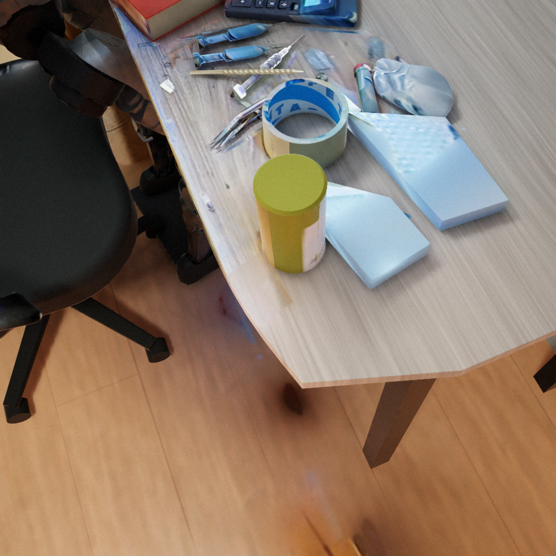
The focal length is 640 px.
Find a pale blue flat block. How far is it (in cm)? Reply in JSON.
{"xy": [436, 170], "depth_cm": 67.3}
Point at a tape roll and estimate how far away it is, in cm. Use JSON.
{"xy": [277, 101], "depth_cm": 70.6}
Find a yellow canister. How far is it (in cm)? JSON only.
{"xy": [278, 210], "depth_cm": 54.7}
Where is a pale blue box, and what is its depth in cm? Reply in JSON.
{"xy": [390, 248], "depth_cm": 63.2}
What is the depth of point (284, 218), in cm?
55.3
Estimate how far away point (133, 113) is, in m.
1.028
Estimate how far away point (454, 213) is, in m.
0.648
